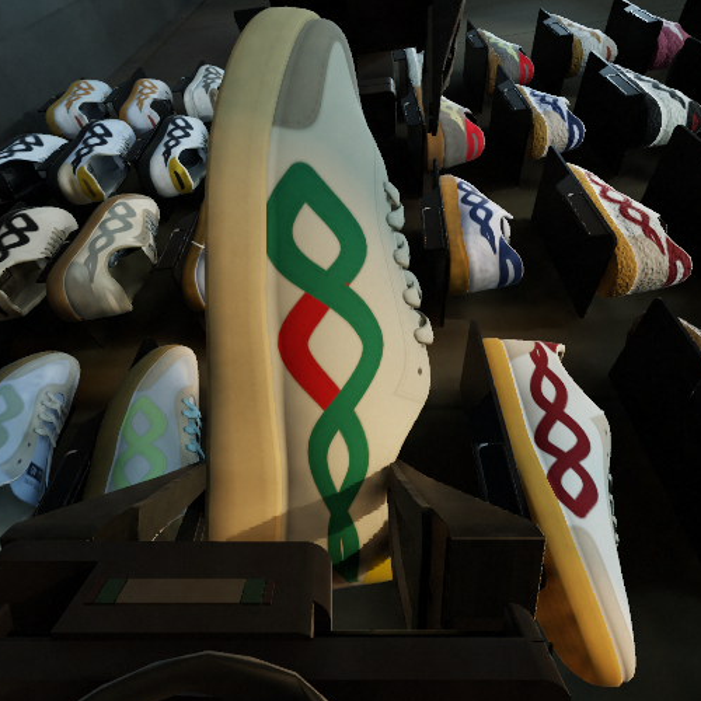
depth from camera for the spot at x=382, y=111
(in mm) Maybe 323 millimetres.
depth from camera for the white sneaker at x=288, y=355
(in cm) Somewhere near 14.1 centimetres.
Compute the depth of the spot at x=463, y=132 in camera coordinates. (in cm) Somewhere near 62.9 centimetres.
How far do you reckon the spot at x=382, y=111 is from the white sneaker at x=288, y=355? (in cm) It comes to 27.4 centimetres.
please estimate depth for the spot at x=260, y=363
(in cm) Maybe 14.1 centimetres.
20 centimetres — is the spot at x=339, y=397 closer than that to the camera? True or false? True.
